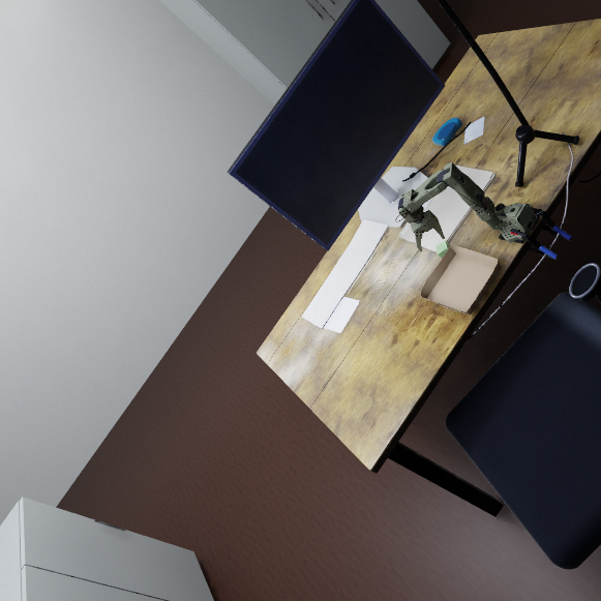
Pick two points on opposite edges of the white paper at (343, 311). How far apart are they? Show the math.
Actual size ≈ 11.6 cm
Edge pixels: (332, 330), (351, 298)
Size in pixels = √((351 − 332)² + (330 − 298)²) = 37 px
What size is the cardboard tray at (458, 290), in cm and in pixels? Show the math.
Actual size ≈ 16.6 cm
Edge pixels: (444, 307), (476, 252)
Size in pixels = √((476 − 444)² + (307 − 252)²) = 64 px
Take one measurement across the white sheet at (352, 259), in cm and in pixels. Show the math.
Actual size ≈ 39.9 cm
Edge pixels: (312, 323), (377, 222)
Size in pixels = √((377 − 312)² + (323 − 222)²) = 120 px
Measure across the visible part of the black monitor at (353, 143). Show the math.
Actual size ≈ 62.9 cm
Edge pixels: (294, 225), (418, 54)
Size in pixels = √((418 − 294)² + (225 − 54)²) = 211 px
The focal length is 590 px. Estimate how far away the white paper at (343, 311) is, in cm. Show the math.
Distance from the camera = focal length × actual size ÷ size in pixels = 590 × 11.6 ÷ 37 = 185.0 cm
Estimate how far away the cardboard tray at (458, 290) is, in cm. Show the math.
Distance from the camera = focal length × actual size ÷ size in pixels = 590 × 16.6 ÷ 64 = 153.0 cm
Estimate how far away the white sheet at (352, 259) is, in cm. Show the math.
Distance from the camera = focal length × actual size ÷ size in pixels = 590 × 39.9 ÷ 120 = 196.2 cm
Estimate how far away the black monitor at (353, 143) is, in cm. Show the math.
Distance from the camera = focal length × actual size ÷ size in pixels = 590 × 62.9 ÷ 211 = 175.9 cm
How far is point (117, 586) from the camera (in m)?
2.11
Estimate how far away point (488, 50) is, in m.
2.07
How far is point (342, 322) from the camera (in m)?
1.82
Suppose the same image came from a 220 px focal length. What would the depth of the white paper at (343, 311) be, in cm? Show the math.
Distance from the camera = focal length × actual size ÷ size in pixels = 220 × 11.6 ÷ 37 = 69.0 cm
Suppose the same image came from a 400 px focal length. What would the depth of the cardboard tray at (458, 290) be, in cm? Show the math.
Distance from the camera = focal length × actual size ÷ size in pixels = 400 × 16.6 ÷ 64 = 103.8 cm
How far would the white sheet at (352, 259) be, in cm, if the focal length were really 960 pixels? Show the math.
Distance from the camera = focal length × actual size ÷ size in pixels = 960 × 39.9 ÷ 120 = 319.2 cm
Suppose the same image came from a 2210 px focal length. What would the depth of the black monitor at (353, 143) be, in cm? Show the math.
Distance from the camera = focal length × actual size ÷ size in pixels = 2210 × 62.9 ÷ 211 = 658.8 cm
